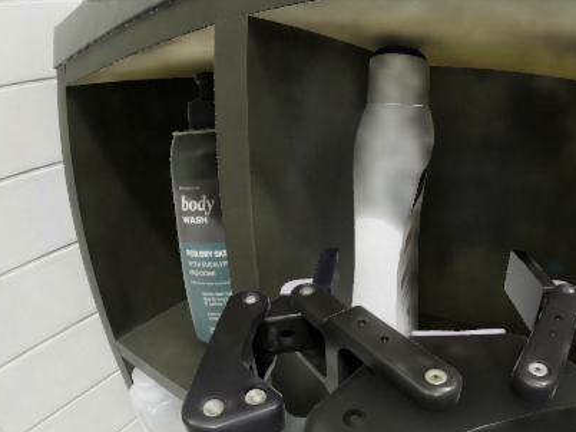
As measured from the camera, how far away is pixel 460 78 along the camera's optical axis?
25.2cm

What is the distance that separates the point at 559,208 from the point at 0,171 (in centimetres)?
45.1

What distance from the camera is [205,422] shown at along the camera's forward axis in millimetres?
67

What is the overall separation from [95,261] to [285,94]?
0.24m

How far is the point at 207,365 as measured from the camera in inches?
3.35

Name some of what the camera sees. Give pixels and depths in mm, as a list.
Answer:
- white bottle (380, 216): 163 mm

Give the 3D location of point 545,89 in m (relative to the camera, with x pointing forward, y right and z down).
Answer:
(0.213, 0.188, -0.102)

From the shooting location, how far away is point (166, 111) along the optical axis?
13.04 inches

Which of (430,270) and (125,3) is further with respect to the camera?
(430,270)

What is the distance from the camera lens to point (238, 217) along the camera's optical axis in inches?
6.07

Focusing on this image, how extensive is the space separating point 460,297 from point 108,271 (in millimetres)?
325

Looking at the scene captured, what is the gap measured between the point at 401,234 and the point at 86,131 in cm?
26.0

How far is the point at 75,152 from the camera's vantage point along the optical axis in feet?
0.86

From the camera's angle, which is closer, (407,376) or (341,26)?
(407,376)

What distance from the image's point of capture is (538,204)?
0.778ft

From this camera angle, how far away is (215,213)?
0.826ft

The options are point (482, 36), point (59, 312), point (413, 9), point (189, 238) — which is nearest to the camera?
point (413, 9)

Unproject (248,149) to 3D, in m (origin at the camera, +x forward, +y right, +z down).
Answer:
(0.141, -0.016, -0.026)
